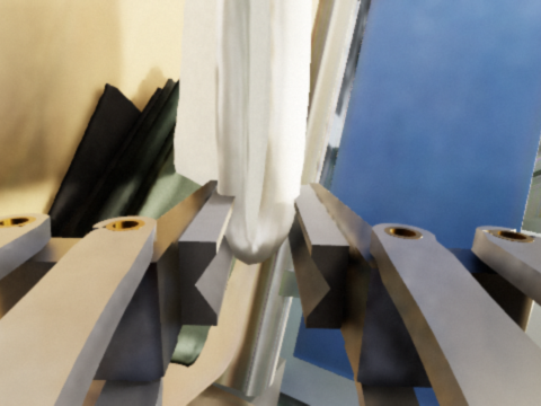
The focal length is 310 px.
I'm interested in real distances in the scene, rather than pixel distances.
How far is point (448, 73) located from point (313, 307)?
0.599m

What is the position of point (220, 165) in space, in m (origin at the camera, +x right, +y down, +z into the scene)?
(-0.016, -0.012, 0.100)

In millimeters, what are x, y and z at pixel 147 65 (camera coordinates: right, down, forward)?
(-100, -111, 249)

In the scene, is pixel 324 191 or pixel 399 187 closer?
pixel 324 191

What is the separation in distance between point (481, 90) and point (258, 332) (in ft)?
1.850

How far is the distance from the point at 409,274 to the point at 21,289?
0.057 meters

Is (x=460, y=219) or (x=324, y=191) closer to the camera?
(x=324, y=191)

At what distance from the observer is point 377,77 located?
0.571 meters

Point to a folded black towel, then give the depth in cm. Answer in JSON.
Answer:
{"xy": [118, 121], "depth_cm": 22.3}

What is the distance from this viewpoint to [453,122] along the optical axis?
52.0cm

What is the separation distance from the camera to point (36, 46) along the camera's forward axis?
17.5cm

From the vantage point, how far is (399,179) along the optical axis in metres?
0.539

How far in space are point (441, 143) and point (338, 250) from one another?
54.6cm

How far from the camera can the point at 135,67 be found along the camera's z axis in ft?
0.786

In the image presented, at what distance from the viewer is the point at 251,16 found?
0.105 meters

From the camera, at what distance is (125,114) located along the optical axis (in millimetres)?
228

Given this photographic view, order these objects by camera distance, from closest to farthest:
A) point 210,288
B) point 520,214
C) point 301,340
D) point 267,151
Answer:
point 210,288 < point 267,151 < point 520,214 < point 301,340

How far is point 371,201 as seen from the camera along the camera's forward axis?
0.551m
